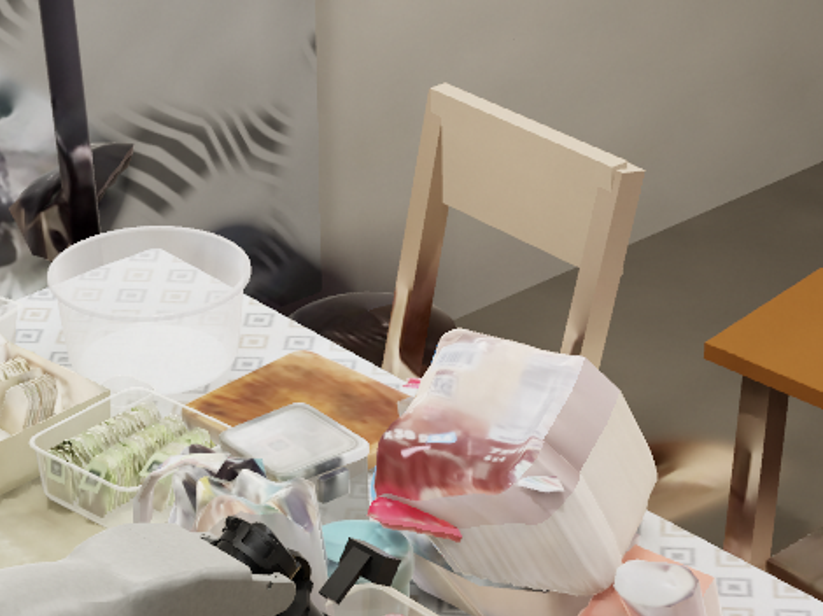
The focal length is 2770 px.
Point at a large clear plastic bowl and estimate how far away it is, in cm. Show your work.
Pixel: (128, 291)
Endpoints: (50, 291), (241, 322)
Size in pixels = √((241 - 50)² + (322 - 291)²) = 193 px
Real size ≈ 20.9 cm
Distance = focal length × real size / size in pixels = 2770 × 20.9 / 193 = 300.0 cm
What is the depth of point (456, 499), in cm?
249.2
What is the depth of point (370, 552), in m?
2.252
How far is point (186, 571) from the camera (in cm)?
204.2
